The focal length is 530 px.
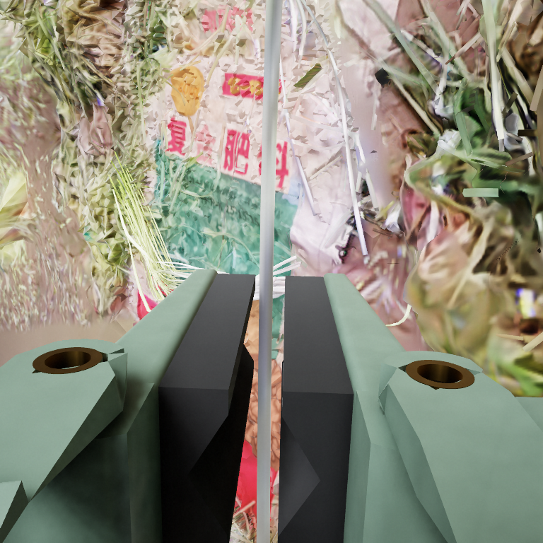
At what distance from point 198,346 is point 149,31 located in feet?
3.15

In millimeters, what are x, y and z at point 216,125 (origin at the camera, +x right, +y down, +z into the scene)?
(-85, -226, 817)

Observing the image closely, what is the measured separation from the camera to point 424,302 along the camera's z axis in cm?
40.0

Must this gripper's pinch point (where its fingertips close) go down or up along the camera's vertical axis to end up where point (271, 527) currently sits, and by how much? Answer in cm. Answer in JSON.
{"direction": "down", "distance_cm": 37.8}

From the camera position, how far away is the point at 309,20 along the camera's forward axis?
628mm

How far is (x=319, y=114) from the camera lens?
660 millimetres

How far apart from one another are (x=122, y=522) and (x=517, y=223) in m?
0.41

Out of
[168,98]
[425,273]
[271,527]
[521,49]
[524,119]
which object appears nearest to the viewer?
[521,49]

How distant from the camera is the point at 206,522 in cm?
6.0

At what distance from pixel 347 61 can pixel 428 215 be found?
0.722 ft

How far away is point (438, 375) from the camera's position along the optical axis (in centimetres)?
5.0

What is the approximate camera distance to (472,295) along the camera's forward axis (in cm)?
39.0

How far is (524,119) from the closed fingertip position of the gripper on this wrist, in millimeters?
305

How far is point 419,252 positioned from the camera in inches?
18.83

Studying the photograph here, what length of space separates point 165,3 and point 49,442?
37.83 inches

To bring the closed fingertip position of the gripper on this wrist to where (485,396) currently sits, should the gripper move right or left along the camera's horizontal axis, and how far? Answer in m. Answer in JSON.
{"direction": "right", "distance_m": 0.018}

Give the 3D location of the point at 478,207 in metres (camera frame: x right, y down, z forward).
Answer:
(0.169, -0.052, 0.431)

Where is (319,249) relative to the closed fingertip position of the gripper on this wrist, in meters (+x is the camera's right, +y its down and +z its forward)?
(0.060, -0.039, 0.551)

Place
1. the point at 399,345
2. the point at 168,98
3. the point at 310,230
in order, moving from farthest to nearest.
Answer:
the point at 168,98, the point at 310,230, the point at 399,345

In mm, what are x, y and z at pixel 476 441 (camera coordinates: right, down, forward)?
(15, 12, 38)

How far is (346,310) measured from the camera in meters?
0.08

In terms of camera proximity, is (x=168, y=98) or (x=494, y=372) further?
(x=168, y=98)

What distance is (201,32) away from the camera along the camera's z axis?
825mm

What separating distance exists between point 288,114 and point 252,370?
0.61 metres

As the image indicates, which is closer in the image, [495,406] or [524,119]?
[495,406]

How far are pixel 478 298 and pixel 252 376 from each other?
0.32m
